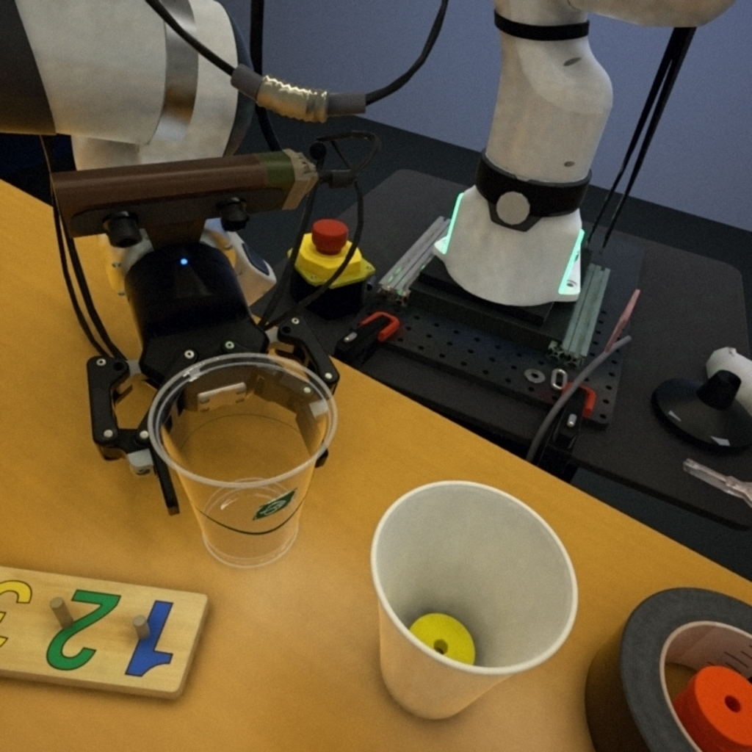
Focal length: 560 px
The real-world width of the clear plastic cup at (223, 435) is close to 8.7cm.
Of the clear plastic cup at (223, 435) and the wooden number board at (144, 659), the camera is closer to the wooden number board.
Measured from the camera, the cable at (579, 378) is 57.1cm away.
